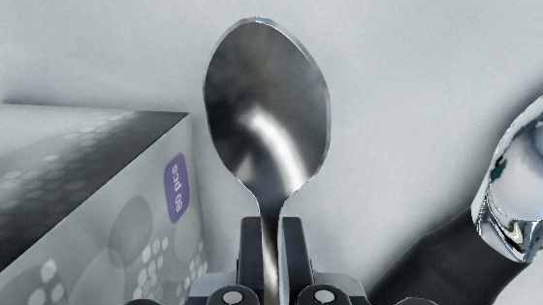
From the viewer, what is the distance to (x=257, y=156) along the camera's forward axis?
0.137m

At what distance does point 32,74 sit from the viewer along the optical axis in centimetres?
21.1

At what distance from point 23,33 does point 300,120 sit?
0.152 metres

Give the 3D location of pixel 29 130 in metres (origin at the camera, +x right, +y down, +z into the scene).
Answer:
(-0.103, -0.009, 0.185)

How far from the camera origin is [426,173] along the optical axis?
0.183 m

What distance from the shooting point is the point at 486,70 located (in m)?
0.161

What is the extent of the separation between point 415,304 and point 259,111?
65mm

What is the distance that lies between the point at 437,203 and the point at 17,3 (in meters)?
0.204

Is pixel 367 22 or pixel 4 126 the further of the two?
pixel 4 126

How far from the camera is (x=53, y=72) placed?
207 millimetres

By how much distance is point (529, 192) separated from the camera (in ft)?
0.520

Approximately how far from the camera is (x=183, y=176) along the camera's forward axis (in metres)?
0.195

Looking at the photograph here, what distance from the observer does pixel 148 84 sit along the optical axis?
0.648 ft

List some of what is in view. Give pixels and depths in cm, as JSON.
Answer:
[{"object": "silver spoon", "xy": [261, 109], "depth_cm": 12.8}]

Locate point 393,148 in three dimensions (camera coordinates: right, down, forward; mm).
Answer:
(49, -2, 182)

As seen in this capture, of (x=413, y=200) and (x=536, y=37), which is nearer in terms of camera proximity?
(x=536, y=37)

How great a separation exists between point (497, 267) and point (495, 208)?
0.023 m

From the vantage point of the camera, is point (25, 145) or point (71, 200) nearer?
point (71, 200)
